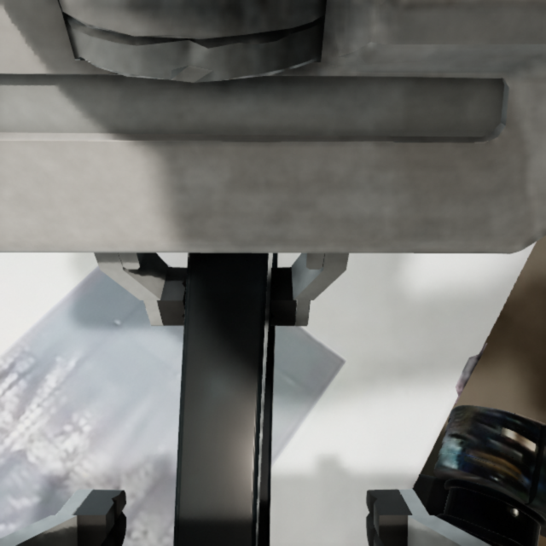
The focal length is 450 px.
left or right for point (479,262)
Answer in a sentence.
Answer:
In this image, point (479,262) sits on the gripper's right.
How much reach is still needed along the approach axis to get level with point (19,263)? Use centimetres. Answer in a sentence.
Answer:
For the fingertips to be even with point (19,263), the arm must advance 18.6 centimetres.
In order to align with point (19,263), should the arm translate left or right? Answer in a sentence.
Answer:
The lateral correction needed for point (19,263) is to the left.
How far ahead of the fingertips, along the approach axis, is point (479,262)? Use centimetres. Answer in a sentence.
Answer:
Looking down the gripper's axis, the fingertips are behind point (479,262) by 18.8 centimetres.
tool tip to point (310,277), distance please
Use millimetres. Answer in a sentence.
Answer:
Point (310,277) lies roughly 80 millimetres from the fingertips.
